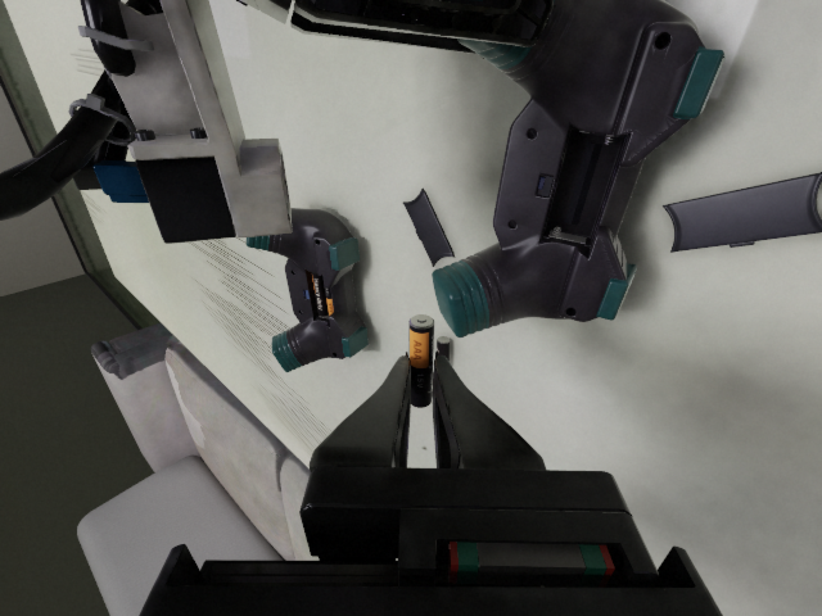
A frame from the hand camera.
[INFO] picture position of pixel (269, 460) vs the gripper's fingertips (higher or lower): Lower
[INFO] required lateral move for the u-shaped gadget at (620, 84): Right
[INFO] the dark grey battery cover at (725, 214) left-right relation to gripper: Right
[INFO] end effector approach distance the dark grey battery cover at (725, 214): 32 mm
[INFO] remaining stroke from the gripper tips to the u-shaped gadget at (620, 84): 39 mm
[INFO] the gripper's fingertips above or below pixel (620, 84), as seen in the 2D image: Below
